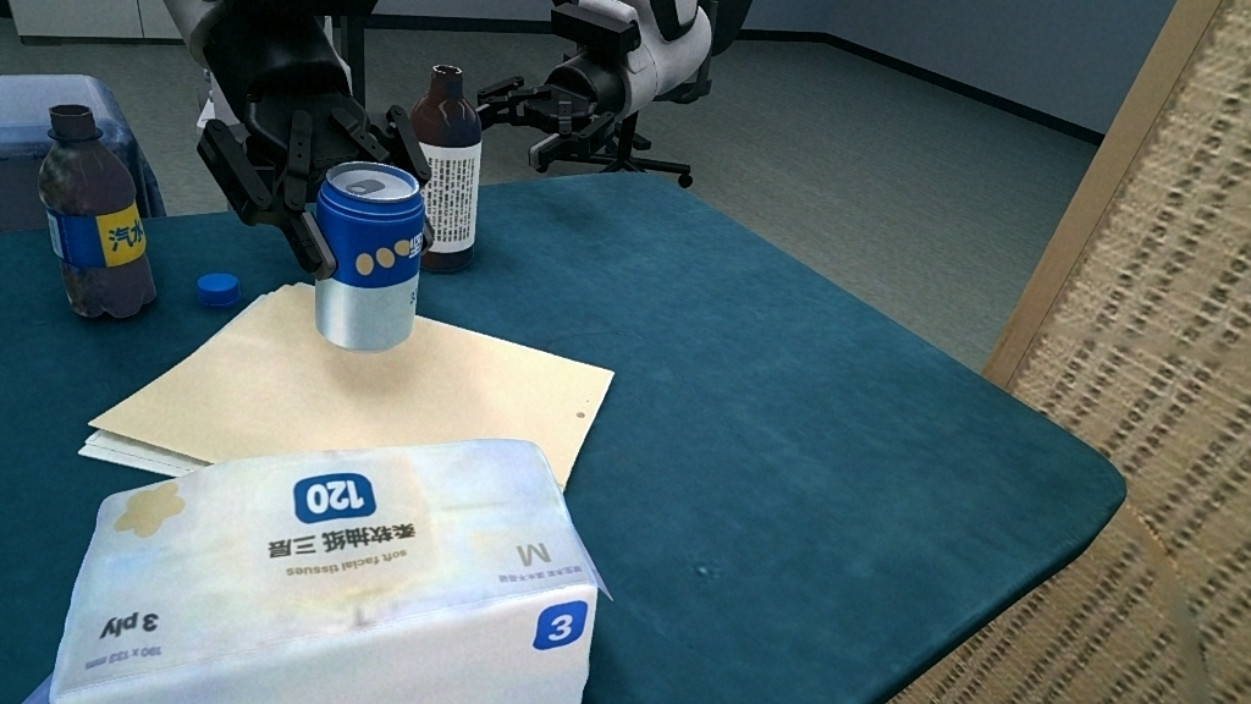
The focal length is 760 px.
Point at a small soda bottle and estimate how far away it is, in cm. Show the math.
Position in the image: (84, 231)
Edges: (64, 104), (121, 317)
Apparent size = √((121 - 64)² + (317 - 104)²) = 220 px
True size ≈ 15.4 cm
Depth = focal length · true size / apparent size = 760 · 15.4 / 220 = 53.2 cm
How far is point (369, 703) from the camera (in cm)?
31.2
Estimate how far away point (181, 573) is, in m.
0.29
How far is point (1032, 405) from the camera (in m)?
0.76
